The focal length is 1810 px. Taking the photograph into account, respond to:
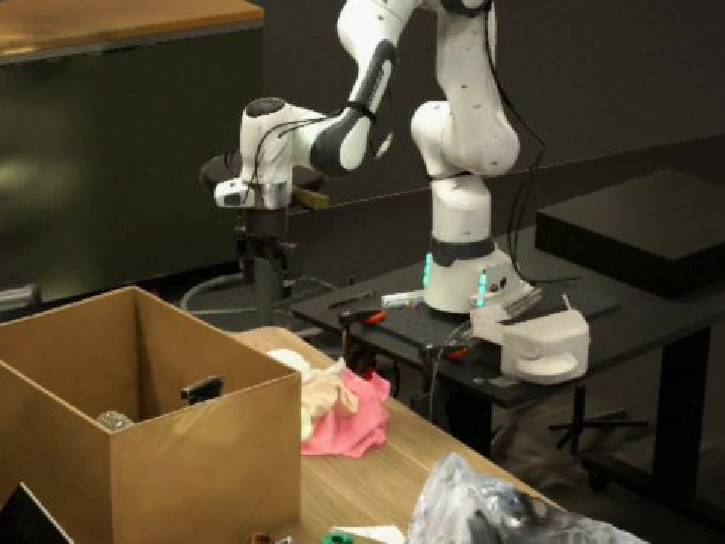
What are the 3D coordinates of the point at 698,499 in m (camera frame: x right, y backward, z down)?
(0.782, -4.215, 0.529)

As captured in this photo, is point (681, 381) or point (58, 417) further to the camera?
point (681, 381)

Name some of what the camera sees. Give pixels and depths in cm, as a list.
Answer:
- peach cloth (316,395): 318.7 cm
- pink cloth (370,429): 319.6 cm

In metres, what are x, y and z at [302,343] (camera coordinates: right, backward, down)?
(-0.118, -3.577, 0.142)

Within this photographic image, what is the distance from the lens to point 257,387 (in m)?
2.784

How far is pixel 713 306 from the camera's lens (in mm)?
3665

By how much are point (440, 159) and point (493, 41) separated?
251mm

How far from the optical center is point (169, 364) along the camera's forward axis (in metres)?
3.117

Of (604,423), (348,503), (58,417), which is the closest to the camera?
(58,417)

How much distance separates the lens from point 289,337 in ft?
11.821

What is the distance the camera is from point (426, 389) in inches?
132.36

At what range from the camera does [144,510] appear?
2.706 m

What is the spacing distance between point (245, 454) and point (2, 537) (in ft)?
1.282

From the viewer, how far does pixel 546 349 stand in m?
3.276

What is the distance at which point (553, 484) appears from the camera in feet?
14.710

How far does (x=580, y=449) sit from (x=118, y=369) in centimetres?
179.8

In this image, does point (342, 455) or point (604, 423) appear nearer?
point (342, 455)

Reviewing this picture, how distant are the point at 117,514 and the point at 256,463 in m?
0.254
